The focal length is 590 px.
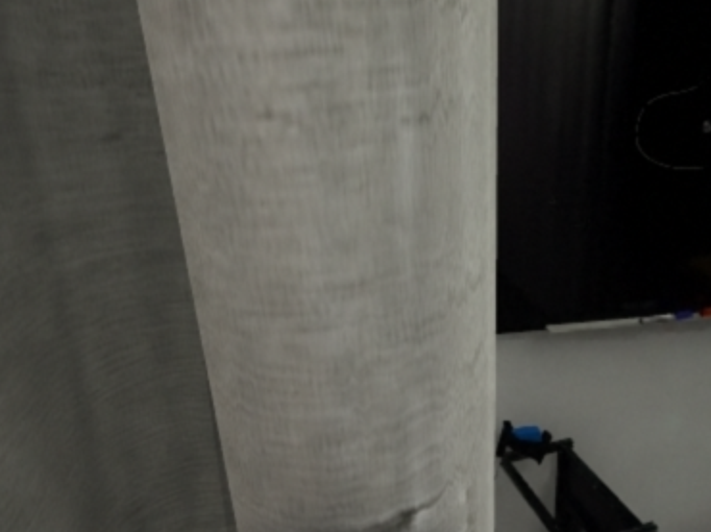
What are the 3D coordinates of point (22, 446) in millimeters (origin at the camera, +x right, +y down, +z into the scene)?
(-93, 51, 175)

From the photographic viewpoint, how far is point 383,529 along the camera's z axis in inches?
4.95

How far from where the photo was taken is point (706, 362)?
152.1 centimetres

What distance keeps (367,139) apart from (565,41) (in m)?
1.279

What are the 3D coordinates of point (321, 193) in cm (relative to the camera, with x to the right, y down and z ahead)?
(-0.5, -1.2, 10.1)

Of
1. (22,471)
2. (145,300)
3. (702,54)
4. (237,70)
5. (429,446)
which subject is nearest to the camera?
(237,70)

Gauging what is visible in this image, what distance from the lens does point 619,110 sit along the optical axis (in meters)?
1.265

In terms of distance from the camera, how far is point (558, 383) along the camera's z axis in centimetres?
150.6

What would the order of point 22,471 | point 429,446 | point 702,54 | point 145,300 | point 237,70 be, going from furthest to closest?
point 702,54 → point 145,300 → point 22,471 → point 429,446 → point 237,70

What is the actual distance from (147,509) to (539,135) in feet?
3.931

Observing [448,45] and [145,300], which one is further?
[145,300]

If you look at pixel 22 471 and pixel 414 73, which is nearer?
pixel 414 73

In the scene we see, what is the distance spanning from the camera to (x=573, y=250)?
1360 mm

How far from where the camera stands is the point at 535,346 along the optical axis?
1.468 meters

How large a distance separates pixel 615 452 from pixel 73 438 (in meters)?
1.675

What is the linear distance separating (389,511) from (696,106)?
1.443 meters

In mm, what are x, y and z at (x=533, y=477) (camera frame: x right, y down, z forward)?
(496, 586, 1595)

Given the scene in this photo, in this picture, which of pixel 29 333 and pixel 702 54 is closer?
pixel 29 333

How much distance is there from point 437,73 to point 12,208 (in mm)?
141

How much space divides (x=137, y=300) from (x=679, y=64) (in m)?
1.369

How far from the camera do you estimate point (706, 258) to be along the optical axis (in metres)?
1.395

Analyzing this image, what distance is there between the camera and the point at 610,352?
1.489 m

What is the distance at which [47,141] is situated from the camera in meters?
0.198
